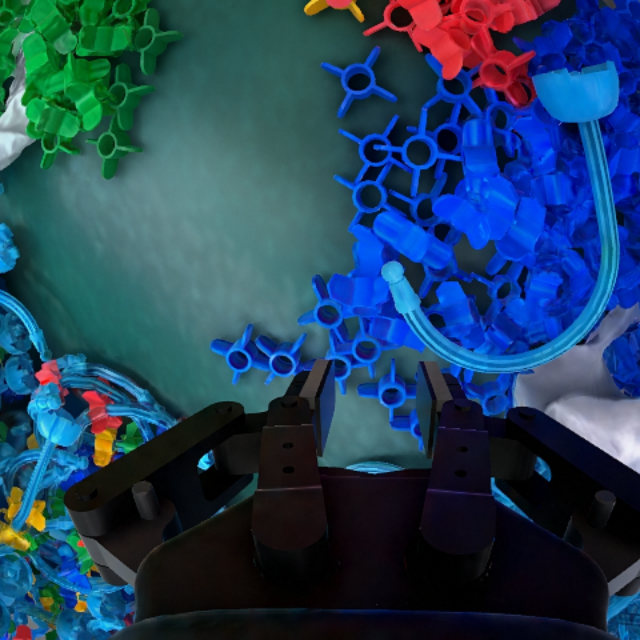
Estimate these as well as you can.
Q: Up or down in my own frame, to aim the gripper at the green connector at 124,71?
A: up
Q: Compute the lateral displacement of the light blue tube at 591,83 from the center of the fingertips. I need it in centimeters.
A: right by 10.2 cm
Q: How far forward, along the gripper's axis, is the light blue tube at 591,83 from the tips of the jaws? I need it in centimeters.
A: ~3.1 cm
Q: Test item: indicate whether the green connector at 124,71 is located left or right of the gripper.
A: left
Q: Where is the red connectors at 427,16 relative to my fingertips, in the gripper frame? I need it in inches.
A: right by 1.2 in, up by 7.5 in and forward by 3.4 in
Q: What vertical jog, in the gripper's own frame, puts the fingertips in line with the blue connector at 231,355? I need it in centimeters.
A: down by 4.2 cm
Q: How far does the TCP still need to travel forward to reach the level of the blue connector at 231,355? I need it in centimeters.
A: ~14.8 cm
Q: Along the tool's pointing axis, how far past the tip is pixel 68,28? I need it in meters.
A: ~0.086 m
